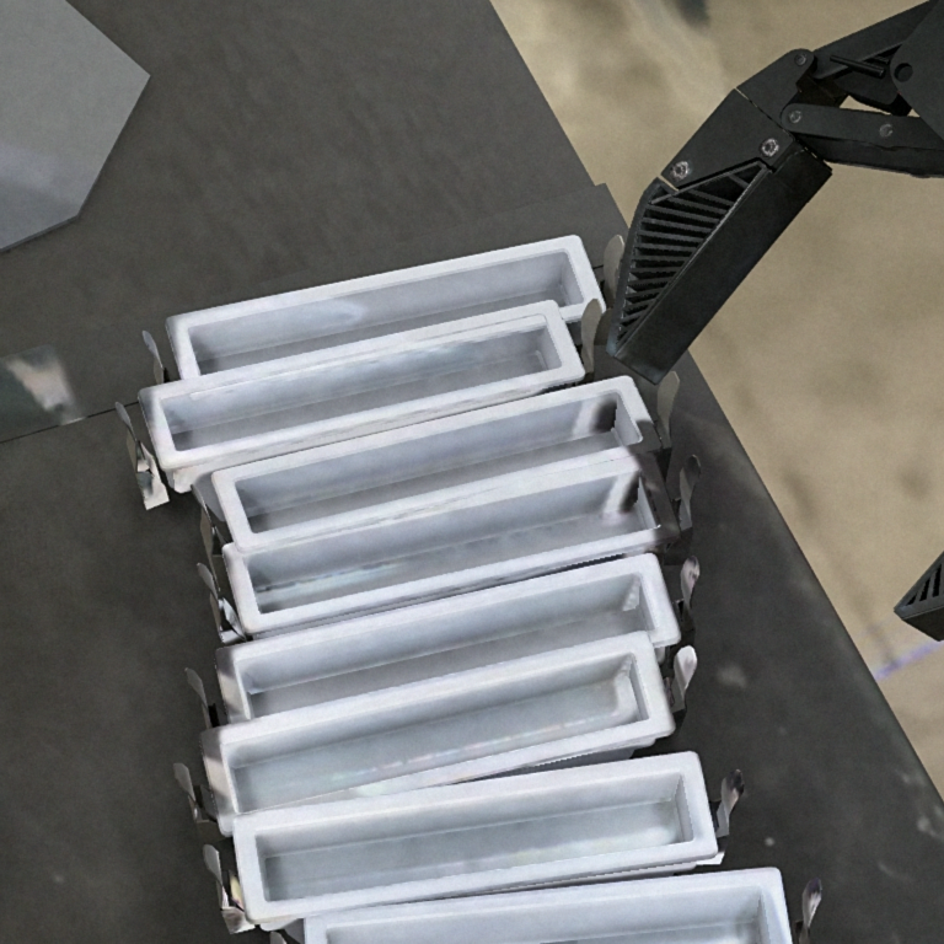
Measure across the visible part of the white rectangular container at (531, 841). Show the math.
Actual span ≈ 15.1 cm
Opposite edges: (216, 886), (731, 814)
Span in pixels = sqrt((731 - 216)^2 + (886 - 814)^2) = 520 px
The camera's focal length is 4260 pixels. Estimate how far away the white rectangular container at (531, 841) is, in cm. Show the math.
Depth = focal length * actual span / span in pixels = 4260 * 15.1 / 520 = 123.7 cm
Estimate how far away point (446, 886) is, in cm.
121.8
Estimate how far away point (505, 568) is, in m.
1.29
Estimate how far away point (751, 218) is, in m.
1.09
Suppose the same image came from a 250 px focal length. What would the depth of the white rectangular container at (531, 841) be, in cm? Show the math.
Depth = focal length * actual span / span in pixels = 250 * 15.1 / 520 = 7.3 cm
